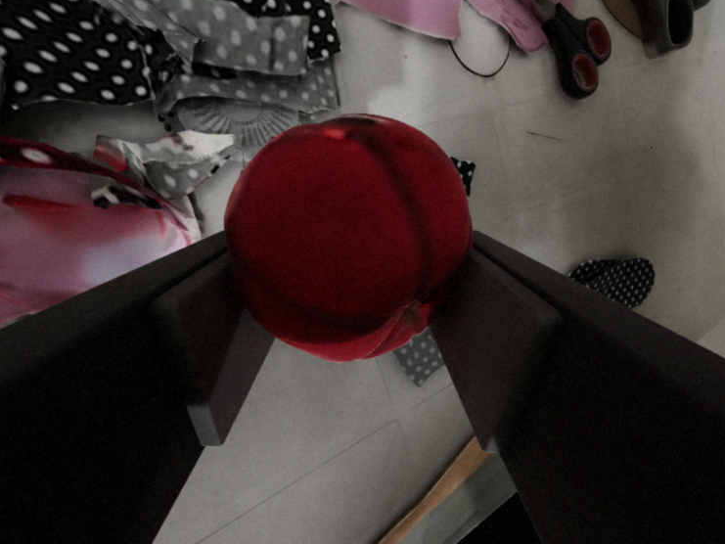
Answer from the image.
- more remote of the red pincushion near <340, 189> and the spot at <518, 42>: the spot at <518, 42>
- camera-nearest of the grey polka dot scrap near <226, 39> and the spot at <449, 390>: the grey polka dot scrap near <226, 39>
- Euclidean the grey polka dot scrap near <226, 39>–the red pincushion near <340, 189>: 118 mm
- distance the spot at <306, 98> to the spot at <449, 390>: 207 mm
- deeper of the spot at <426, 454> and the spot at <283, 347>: the spot at <426, 454>
